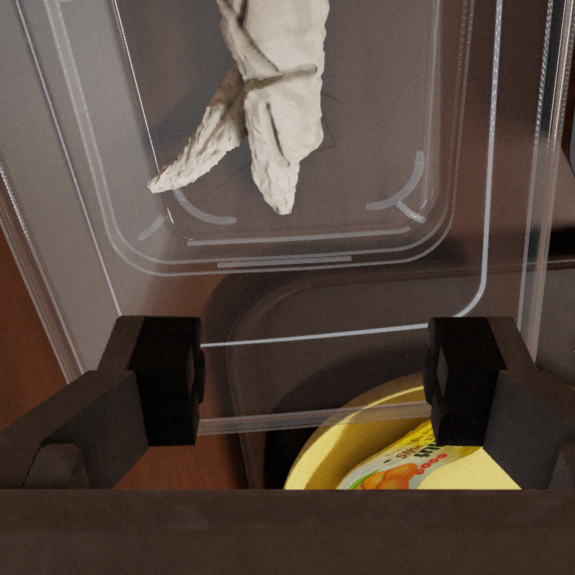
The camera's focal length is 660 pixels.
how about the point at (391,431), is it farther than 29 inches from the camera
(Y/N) N
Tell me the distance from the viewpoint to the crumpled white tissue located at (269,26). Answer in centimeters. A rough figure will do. 20
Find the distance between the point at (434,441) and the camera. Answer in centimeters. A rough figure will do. 31
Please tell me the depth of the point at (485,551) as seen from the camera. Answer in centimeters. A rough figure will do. 7
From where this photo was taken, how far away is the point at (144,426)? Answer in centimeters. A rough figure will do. 11
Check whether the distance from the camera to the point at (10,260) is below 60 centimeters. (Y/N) Y
